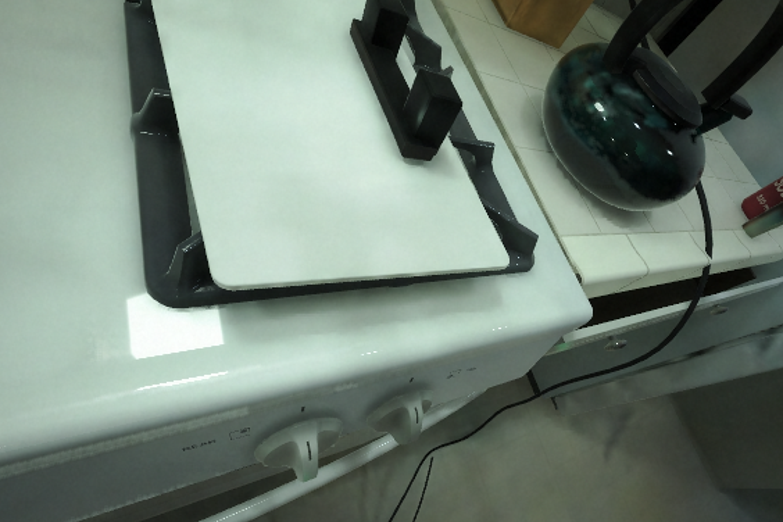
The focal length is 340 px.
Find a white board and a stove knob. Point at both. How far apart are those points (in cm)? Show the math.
White board: at (290, 157), depth ≈ 19.3 cm
Stove knob: at (403, 421), depth ≈ 25.2 cm
Difference across the image ≈ 17.7 cm
Depth difference = 25.2 − 19.3 = 5.9 cm
Total distance = √(difference across the image² + depth difference²) = √(17.7² + 5.9²) = 18.7 cm
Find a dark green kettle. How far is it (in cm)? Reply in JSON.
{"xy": [599, 154], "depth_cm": 33.2}
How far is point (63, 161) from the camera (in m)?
0.175
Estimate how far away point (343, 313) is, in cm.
20.5
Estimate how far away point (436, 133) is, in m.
0.228
